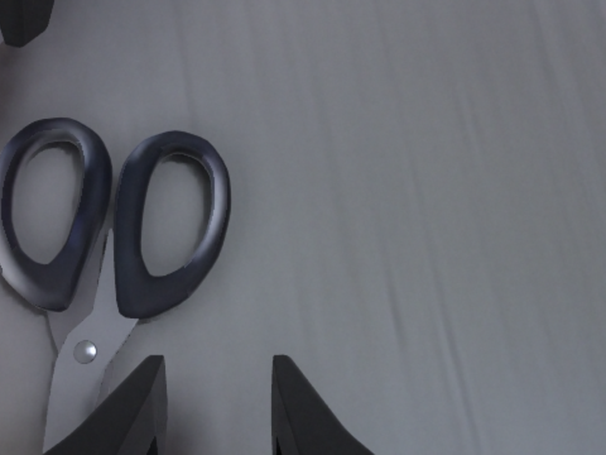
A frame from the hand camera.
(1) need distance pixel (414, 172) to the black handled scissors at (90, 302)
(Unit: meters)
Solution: Approx. 0.096 m
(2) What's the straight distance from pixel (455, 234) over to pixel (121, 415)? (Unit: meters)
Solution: Approx. 0.116 m
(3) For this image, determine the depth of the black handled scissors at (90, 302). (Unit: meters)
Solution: Approx. 0.157 m
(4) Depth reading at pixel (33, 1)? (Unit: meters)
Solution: Approx. 0.122 m
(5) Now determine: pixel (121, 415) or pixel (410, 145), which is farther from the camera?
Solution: Pixel (410, 145)
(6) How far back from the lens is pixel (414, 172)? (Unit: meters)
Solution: Approx. 0.179 m
